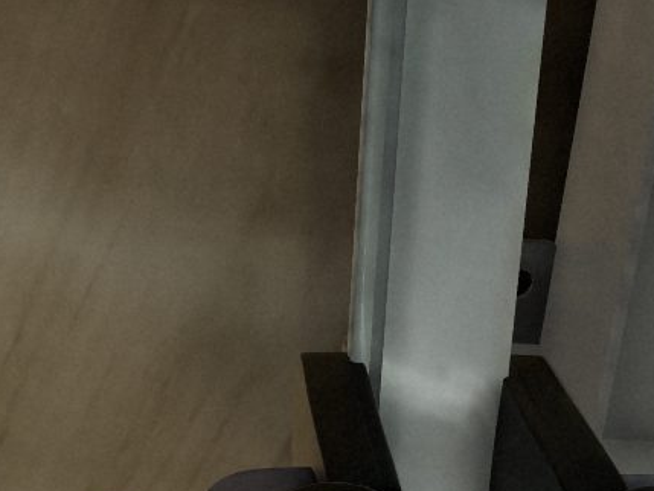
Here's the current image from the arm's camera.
Of the spot at pixel 423,447 and the spot at pixel 246,46, the one with the larger depth is the spot at pixel 246,46.
Of the spot at pixel 392,136 and the spot at pixel 179,237, the one with the larger depth is the spot at pixel 179,237.
Of the spot at pixel 642,121 and the spot at pixel 290,391, the one with the larger depth is the spot at pixel 290,391.
The depth at the spot at pixel 205,46 is 255 millimeters.
